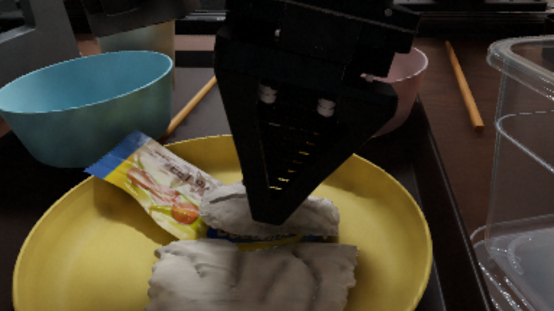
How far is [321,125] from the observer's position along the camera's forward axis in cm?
18.8

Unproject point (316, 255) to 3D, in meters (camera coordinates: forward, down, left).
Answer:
(0.219, 0.046, -0.018)

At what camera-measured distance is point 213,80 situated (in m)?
0.45

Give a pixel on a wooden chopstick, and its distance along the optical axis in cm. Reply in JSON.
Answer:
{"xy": [467, 99], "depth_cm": 40.0}

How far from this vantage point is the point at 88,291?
0.713ft

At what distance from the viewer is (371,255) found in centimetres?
23.3

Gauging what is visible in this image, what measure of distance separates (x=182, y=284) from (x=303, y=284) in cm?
5.1

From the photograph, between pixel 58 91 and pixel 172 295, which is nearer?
pixel 172 295

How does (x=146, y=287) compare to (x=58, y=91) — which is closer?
(x=146, y=287)

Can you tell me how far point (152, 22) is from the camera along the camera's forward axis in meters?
0.19

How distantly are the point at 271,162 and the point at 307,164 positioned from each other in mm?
15

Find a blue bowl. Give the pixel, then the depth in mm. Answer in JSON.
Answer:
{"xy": [83, 96], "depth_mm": 384}

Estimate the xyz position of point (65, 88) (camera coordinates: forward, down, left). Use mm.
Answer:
(377, -53, 166)

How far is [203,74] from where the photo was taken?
48.6 cm

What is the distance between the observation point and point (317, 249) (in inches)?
8.86

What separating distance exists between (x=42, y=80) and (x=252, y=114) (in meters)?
0.26

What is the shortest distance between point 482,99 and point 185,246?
30.8 cm

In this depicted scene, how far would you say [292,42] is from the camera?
15.8 centimetres

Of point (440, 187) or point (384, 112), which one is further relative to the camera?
point (440, 187)
